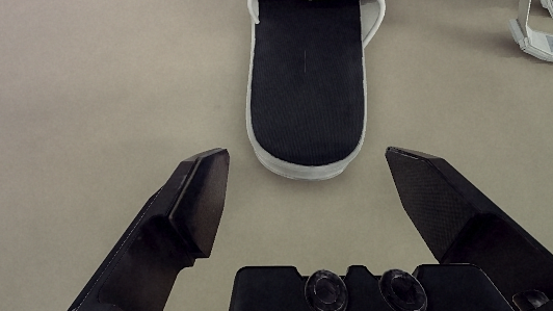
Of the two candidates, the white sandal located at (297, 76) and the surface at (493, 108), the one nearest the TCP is the white sandal located at (297, 76).
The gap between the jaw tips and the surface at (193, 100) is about 110 mm.
